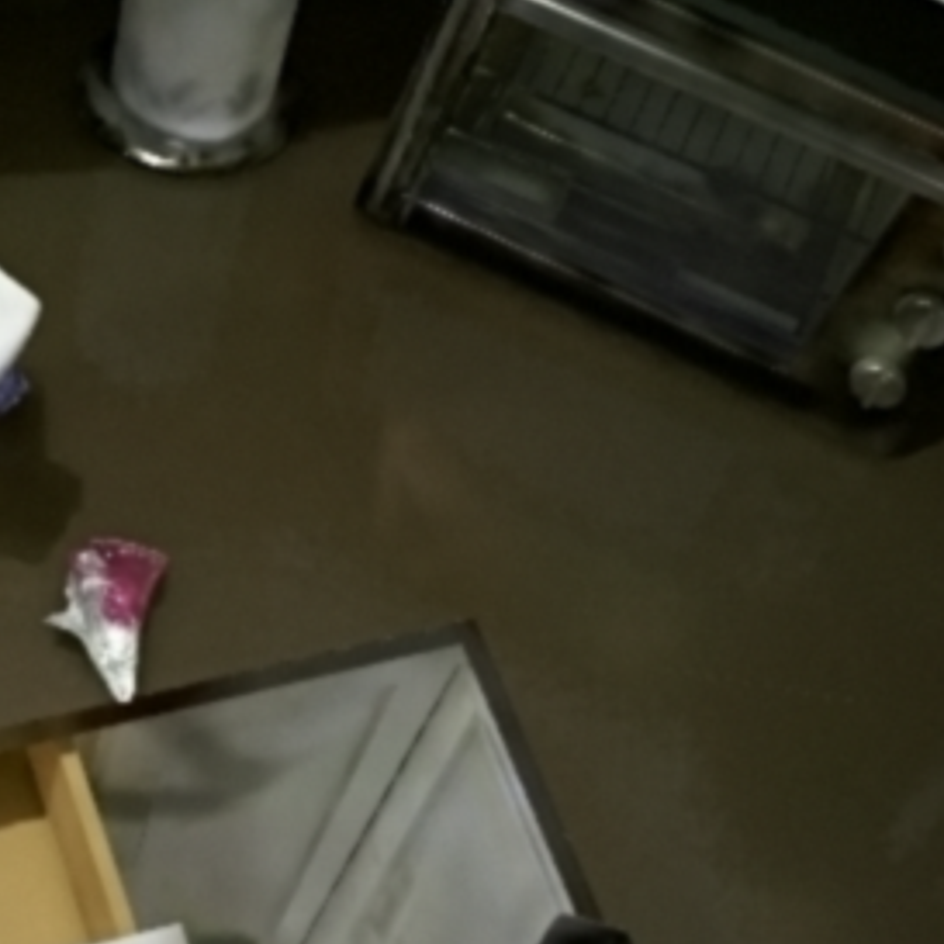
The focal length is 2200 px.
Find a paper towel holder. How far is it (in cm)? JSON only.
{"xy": [108, 122], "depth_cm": 173.1}
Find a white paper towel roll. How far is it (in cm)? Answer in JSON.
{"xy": [171, 63], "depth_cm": 165.4}
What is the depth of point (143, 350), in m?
1.651
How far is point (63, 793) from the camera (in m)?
1.581
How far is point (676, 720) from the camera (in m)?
1.576
